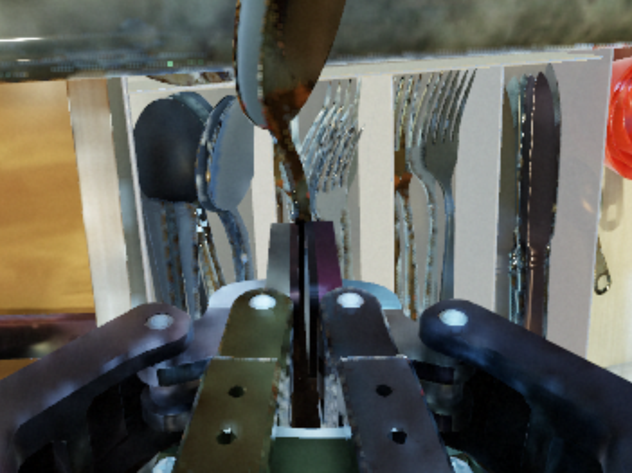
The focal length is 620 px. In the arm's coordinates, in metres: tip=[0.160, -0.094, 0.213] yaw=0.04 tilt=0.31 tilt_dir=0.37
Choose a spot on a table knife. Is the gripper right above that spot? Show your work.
Table knife: at (535, 252)
Spot straight below the gripper: (201, 139)
Gap right in the picture ≈ 0.227 m
Gap up in the picture ≈ -0.094 m
Picture right, in the arm's axes = (cos(yaw), sin(yaw)) = (cos(0.04), sin(0.04)) = (0.999, 0.040)
Picture up, in the arm's axes = (-sin(yaw), cos(yaw)) = (-0.040, 0.999)
Move = gap right · picture right + gap up · picture up = 0.227 · (0.999, 0.040) + (-0.094) · (-0.040, 0.999) = (0.231, -0.085) m
Target = tip + move = (0.160, -0.094) + (0.231, -0.085) = (0.391, -0.179) m
Length of the move = √(0.231² + (-0.085)²) = 0.246 m
Lined up (within 0.02 m)? 0.246 ≥ 0.02, so no
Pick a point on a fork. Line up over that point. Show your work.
Fork: at (332, 209)
Spot straight below the gripper: (201, 139)
Gap right in the picture ≈ 0.081 m
Gap up in the picture ≈ -0.051 m
Picture right, in the arm's axes = (cos(yaw), sin(yaw)) = (cos(0.04), sin(0.04)) = (0.999, 0.040)
Picture up, in the arm's axes = (-sin(yaw), cos(yaw)) = (-0.040, 0.999)
Move = gap right · picture right + gap up · picture up = 0.081 · (0.999, 0.040) + (-0.051) · (-0.040, 0.999) = (0.083, -0.048) m
Target = tip + move = (0.160, -0.094) + (0.083, -0.048) = (0.243, -0.142) m
Length of the move = √(0.083² + (-0.048)²) = 0.096 m
Already lined up (within 0.02 m)? 0.096 ≥ 0.02, so no
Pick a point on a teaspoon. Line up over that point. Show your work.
Teaspoon: at (162, 243)
Spot straight below the gripper: (201, 139)
Gap right in the picture ≈ -0.021 m
Gap up in the picture ≈ -0.059 m
Picture right, in the arm's axes = (cos(yaw), sin(yaw)) = (cos(0.04), sin(0.04)) = (0.999, 0.040)
Picture up, in the arm's axes = (-sin(yaw), cos(yaw)) = (-0.040, 0.999)
Move = gap right · picture right + gap up · picture up = -0.021 · (0.999, 0.040) + (-0.059) · (-0.040, 0.999) = (-0.019, -0.060) m
Target = tip + move = (0.160, -0.094) + (-0.019, -0.060) = (0.141, -0.154) m
Length of the move = √((-0.019)² + (-0.060)²) = 0.063 m
Already lined up (within 0.02 m)? 0.063 ≥ 0.02, so no
